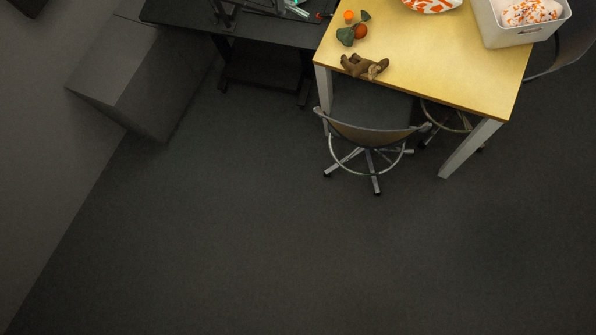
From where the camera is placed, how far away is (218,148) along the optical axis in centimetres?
273.9

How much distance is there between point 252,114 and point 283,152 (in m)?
0.42

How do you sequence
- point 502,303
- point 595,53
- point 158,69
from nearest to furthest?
point 502,303, point 158,69, point 595,53

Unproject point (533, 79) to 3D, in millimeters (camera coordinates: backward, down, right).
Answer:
(-1643, -415, 1108)

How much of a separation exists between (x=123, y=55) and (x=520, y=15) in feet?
7.25

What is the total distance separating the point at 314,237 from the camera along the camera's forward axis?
2.43 metres

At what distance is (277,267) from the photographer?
7.871 ft

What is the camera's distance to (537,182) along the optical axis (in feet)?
7.70

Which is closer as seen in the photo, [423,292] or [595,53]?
[423,292]

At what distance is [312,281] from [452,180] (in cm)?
118.6

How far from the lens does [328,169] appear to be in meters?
2.48

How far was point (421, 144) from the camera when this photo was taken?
247.2 cm

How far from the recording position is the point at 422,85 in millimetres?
1597

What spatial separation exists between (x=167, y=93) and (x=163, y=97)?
0.05 m

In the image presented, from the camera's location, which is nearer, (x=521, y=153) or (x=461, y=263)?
(x=461, y=263)

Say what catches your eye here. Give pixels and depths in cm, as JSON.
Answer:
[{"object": "light grey plastic bin", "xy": [490, 38], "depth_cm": 153.8}, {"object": "brown moose toy", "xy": [358, 64], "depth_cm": 161.2}, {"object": "chair", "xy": [372, 114], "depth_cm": 184.5}, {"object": "plush toy", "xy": [356, 32], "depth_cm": 166.0}]

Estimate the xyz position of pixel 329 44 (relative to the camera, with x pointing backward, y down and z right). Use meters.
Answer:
(-1.727, -0.609, 0.157)

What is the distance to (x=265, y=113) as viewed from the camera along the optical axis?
2779 millimetres
